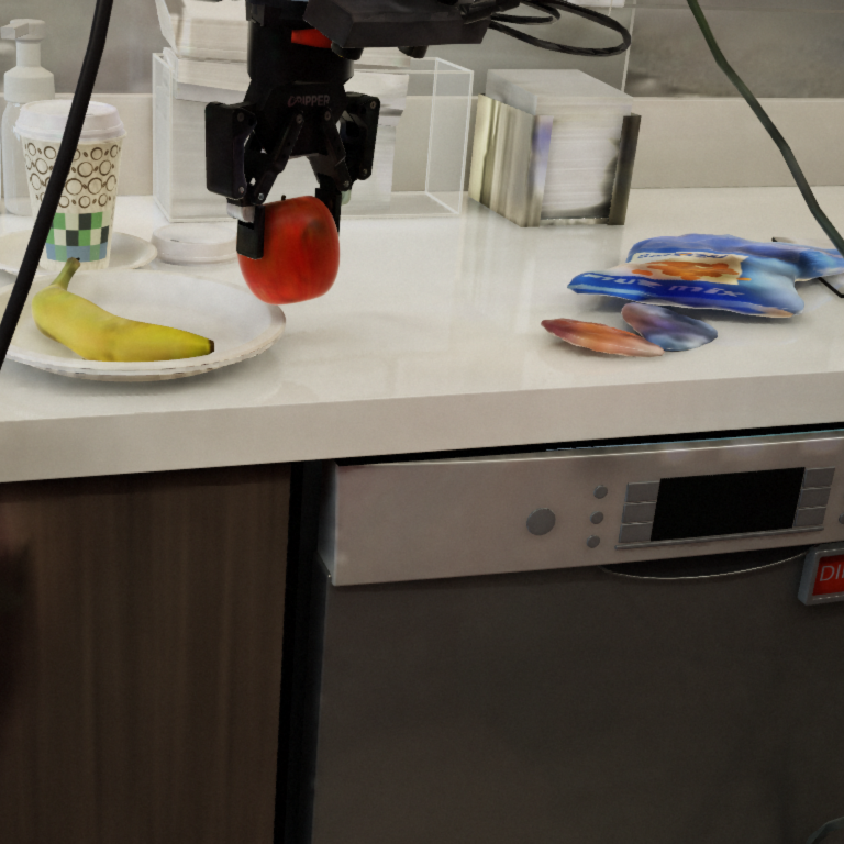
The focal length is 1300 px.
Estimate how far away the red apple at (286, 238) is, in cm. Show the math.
Physical span ≈ 7.2 cm
Endpoints: (280, 200), (297, 303)
Span in pixels = √((297 - 280)² + (303 - 200)²) = 104 px
Depth = focal length × physical span / span in pixels = 1300 × 7.2 / 104 = 90.0 cm
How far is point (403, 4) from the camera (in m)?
0.794
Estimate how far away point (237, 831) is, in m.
0.981
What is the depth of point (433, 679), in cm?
96.6
